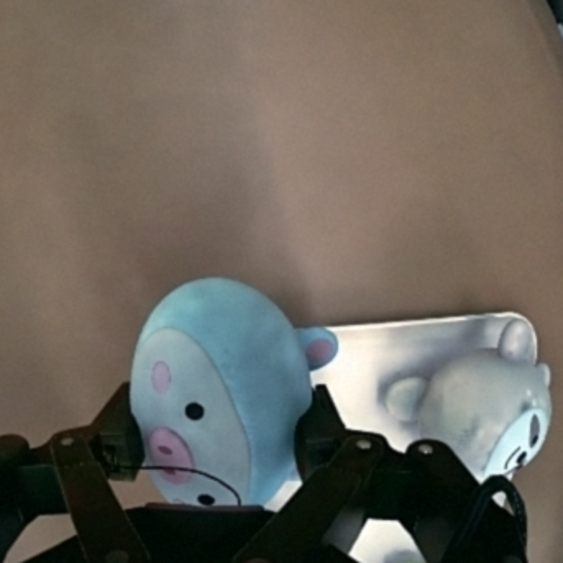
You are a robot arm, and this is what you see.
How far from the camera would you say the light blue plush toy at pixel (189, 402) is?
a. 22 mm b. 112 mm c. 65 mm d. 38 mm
b.
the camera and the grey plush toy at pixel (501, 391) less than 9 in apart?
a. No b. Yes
b.
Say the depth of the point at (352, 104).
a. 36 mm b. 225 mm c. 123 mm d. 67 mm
b.
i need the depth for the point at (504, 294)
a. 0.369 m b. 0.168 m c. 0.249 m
c.
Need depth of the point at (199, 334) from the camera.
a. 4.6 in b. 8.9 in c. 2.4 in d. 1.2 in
a.
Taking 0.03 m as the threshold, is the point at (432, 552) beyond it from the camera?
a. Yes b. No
a.
